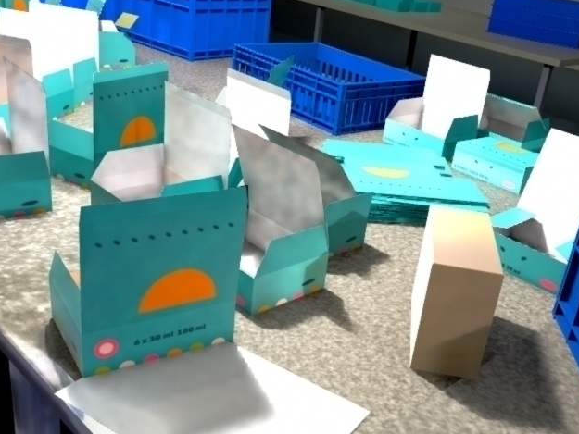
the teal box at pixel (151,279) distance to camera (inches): 31.1
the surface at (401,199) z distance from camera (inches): 51.5
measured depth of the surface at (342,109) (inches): 70.1
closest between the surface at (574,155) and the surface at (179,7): surface at (574,155)
